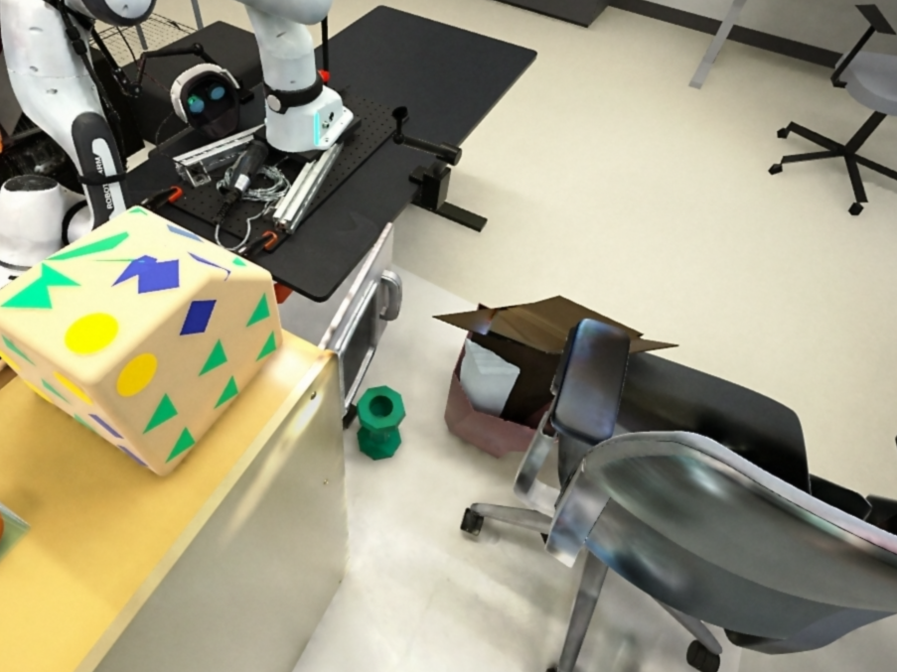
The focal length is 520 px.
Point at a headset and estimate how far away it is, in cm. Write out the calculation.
Position in the image: (210, 89)
Edges: (187, 123), (233, 78)
Apparent size = sqrt((233 - 187)^2 + (123 - 78)^2) = 64 px
Real size ≈ 15.9 cm
Distance from the camera = focal length * real size / apparent size = 520 * 15.9 / 64 = 129.2 cm
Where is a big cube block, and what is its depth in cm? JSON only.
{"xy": [148, 336], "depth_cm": 36.6}
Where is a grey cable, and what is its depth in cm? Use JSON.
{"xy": [264, 197], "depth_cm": 113.3}
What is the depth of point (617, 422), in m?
1.103
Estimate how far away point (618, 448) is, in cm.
69.5
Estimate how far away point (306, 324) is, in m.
1.824
